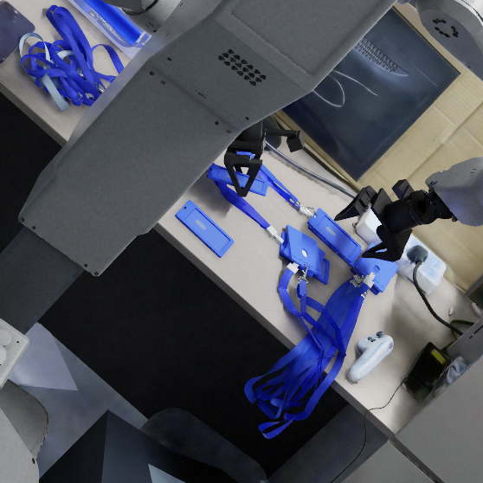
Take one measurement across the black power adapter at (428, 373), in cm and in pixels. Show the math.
True span ≈ 5.3 cm
Edges: (412, 364), (437, 379)
Span in the image = √((437 - 412)² + (379 - 364)²) = 29 px
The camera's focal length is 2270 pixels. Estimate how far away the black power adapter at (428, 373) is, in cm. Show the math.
Depth = focal length · true span / span in the image = 2270 · 5.3 / 29 = 414.9 cm
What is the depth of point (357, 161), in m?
4.292
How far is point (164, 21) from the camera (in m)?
3.722
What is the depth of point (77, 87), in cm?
399.4
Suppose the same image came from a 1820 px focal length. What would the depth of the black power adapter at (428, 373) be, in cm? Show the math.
Depth = focal length · true span / span in the image = 1820 · 5.3 / 29 = 332.6 cm
